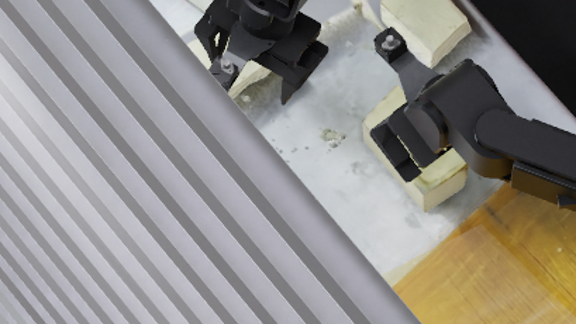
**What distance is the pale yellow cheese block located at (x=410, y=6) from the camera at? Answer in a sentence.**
In this image, the depth of the pale yellow cheese block located at (x=410, y=6) is roughly 372 centimetres.

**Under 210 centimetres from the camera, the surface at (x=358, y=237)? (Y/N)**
N

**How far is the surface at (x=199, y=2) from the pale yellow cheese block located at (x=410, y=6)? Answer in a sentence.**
The vector from the surface at (x=199, y=2) to the pale yellow cheese block located at (x=410, y=6) has a length of 24 centimetres.

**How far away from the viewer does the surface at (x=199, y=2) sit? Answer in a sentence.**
Along the camera's viewing axis, the surface at (x=199, y=2) is 378 centimetres out.

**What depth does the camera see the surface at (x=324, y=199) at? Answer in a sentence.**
The picture puts the surface at (x=324, y=199) at a depth of 371 centimetres.

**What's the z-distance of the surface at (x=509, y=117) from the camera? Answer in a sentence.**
Seen from the camera, the surface at (x=509, y=117) lies at a depth of 339 centimetres.

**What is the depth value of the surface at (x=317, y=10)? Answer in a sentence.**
The depth of the surface at (x=317, y=10) is 378 centimetres.

